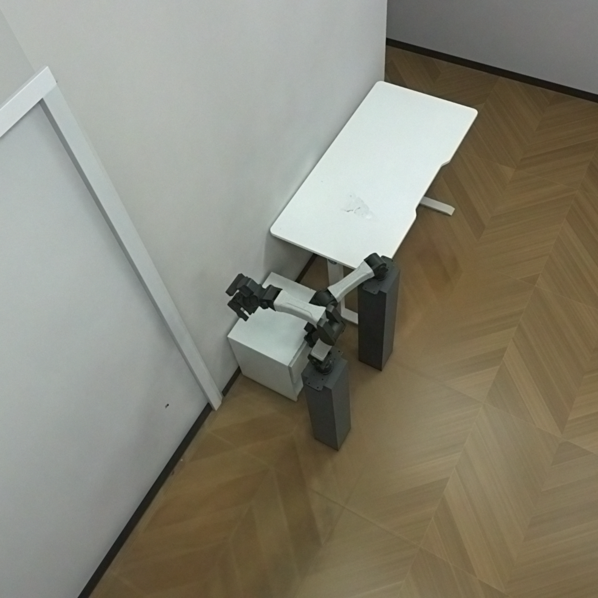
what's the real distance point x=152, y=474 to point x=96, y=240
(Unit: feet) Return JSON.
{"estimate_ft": 4.8}
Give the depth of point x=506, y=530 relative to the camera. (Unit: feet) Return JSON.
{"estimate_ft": 9.3}
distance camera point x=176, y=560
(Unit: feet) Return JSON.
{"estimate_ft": 9.5}
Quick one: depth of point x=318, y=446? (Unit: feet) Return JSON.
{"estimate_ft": 10.2}
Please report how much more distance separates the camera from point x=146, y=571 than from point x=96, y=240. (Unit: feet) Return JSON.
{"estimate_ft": 3.2}
